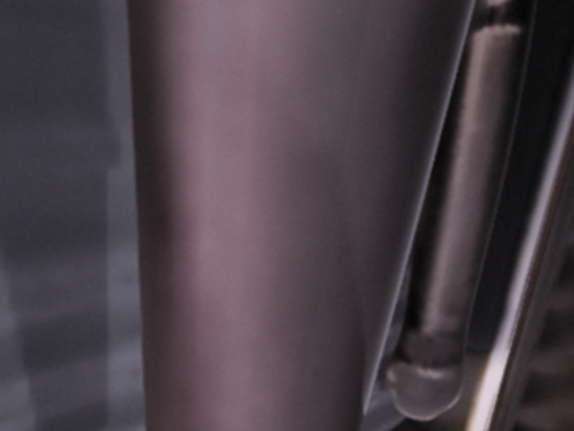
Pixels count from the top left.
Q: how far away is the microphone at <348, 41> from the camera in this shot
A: Roughly 4.5 cm.
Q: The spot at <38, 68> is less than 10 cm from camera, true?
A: no
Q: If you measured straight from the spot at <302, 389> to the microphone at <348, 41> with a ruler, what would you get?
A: Around 3.8 cm, point to point.
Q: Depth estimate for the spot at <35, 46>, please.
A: Around 12.9 cm.
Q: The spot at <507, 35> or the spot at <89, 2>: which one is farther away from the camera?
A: The spot at <507, 35> is farther.
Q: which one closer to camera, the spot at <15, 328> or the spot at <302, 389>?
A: The spot at <302, 389> is nearer.
